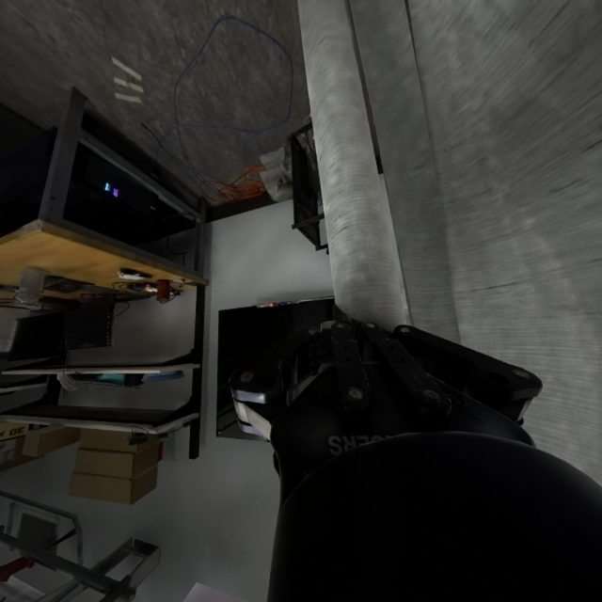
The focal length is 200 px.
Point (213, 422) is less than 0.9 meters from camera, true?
No.
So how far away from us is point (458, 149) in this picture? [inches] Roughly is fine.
Its depth is about 9 inches.
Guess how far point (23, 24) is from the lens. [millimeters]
Roughly 807 millimeters.
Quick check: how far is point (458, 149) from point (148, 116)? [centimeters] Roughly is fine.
I'd say 163 centimeters.
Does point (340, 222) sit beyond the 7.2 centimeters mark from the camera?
Yes.
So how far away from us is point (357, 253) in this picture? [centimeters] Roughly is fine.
Around 15 centimeters.
